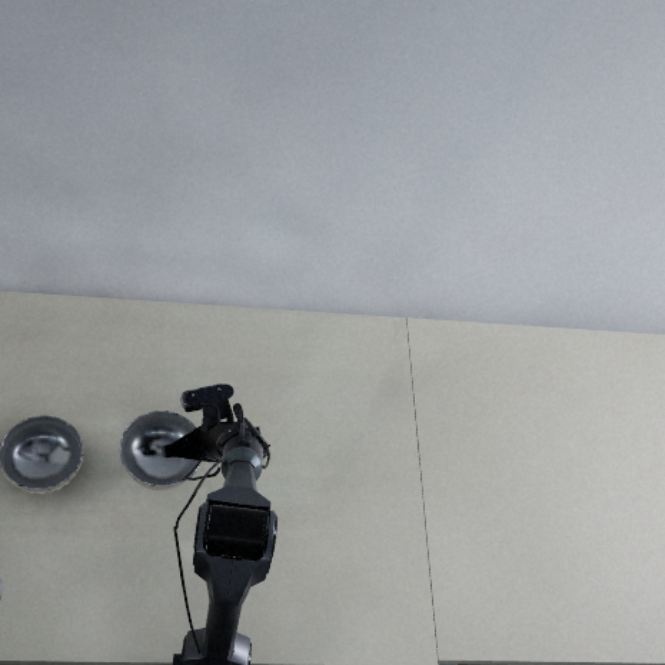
Please tell me the depth of the surface at (12, 346) as seen from the camera. Answer: Approximately 5.6 feet
Range to the steel bowl at pixel (47, 446)? Answer: Approximately 5.2 feet
Give me the range from the camera to the surface at (112, 659). Answer: Approximately 4.7 feet
Estimate how far the steel bowl at pixel (47, 446) lies from the surface at (659, 622) in the physical scene. Answer: Approximately 3.7 feet
How far into the scene is the surface at (659, 622), counting from the camera? Answer: Approximately 5.3 feet
Depth of the surface at (242, 455) from the viewer? Answer: Approximately 4.1 feet
I'm trying to figure out if the surface at (102, 499) or the surface at (505, 331) is closer to the camera. Which? Answer: The surface at (102, 499)
